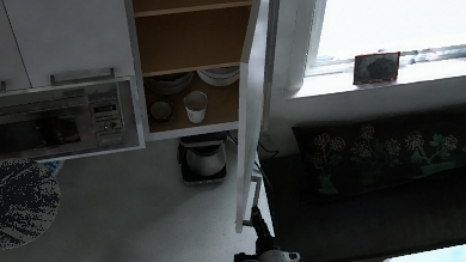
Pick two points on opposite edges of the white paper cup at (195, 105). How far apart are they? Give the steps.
Real size ~ 10.6 cm
Edges: (195, 91), (195, 122)
Size in pixels = 122 - 91 = 31 px
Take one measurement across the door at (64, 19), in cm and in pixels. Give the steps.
Real size ~ 28.6 cm
Edges: (12, 27), (125, 10)
Size in pixels = sqrt((125 - 12)**2 + (27 - 10)**2) = 114 px
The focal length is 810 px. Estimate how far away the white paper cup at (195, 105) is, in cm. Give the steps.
Distance from the camera = focal length * real size / size in pixels = 810 * 10.6 / 31 = 277.0 cm
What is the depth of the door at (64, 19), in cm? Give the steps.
Distance from the camera = focal length * real size / size in pixels = 810 * 28.6 / 114 = 203.2 cm
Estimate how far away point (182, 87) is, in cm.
273.5
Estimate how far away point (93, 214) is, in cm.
307.7
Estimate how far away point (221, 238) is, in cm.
306.7
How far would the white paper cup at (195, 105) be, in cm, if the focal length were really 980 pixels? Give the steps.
Distance from the camera = focal length * real size / size in pixels = 980 * 10.6 / 31 = 335.1 cm
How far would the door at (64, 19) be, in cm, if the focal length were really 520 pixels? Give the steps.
Distance from the camera = focal length * real size / size in pixels = 520 * 28.6 / 114 = 130.5 cm
